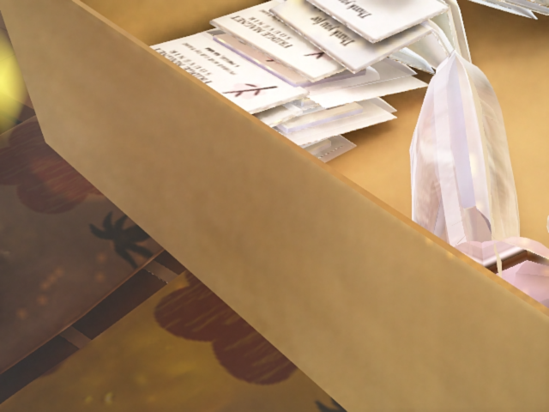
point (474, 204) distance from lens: 0.247 m.
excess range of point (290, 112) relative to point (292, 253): 0.097 m.
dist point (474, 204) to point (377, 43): 0.103 m.
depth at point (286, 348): 0.258 m.
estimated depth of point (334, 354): 0.233 m.
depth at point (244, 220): 0.238 m.
